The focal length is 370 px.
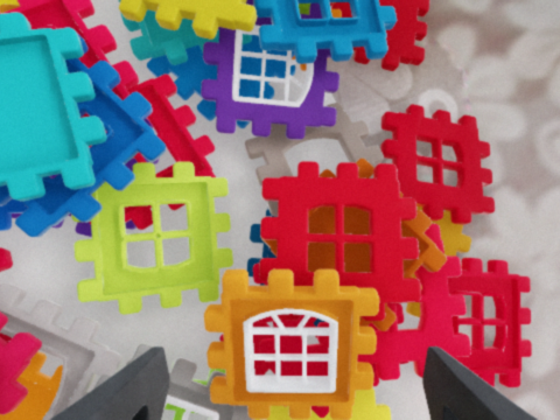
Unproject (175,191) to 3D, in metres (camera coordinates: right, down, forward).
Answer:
(-0.041, -0.007, 0.145)

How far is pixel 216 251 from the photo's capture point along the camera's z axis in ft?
0.482

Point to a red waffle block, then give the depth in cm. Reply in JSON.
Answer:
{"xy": [407, 126], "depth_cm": 16.9}

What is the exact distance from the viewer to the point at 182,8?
5.29 inches

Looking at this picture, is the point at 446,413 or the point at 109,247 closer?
the point at 446,413

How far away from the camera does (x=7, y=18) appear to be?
0.113m

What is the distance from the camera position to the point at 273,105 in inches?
5.88

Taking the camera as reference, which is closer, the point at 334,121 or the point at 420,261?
the point at 420,261

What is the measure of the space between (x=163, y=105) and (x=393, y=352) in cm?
13.1

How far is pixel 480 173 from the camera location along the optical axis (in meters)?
0.169

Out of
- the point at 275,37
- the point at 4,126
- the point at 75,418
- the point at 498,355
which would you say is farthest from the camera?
the point at 498,355

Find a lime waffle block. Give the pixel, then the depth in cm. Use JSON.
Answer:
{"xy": [121, 282], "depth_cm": 13.9}

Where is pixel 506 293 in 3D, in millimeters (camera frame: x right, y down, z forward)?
(105, 39, 165)

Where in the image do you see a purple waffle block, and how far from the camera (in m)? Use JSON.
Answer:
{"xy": [231, 41], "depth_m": 0.146}

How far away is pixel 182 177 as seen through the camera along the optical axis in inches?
5.64

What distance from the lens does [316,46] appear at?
0.461 feet

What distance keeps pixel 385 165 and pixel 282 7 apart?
7.3cm

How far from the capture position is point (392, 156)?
0.543ft

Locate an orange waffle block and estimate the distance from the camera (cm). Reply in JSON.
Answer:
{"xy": [342, 348], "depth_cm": 12.2}

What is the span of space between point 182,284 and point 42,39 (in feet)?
0.306

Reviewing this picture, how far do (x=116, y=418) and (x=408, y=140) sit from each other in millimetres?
149
